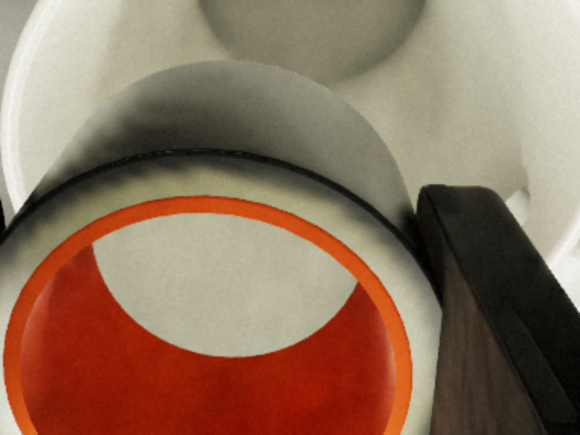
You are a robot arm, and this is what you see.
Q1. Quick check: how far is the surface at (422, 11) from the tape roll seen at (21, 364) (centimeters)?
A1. 17.1 cm

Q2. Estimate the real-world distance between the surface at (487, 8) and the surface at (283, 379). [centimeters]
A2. 10.7 cm

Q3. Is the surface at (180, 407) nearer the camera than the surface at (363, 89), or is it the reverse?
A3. The surface at (180, 407)

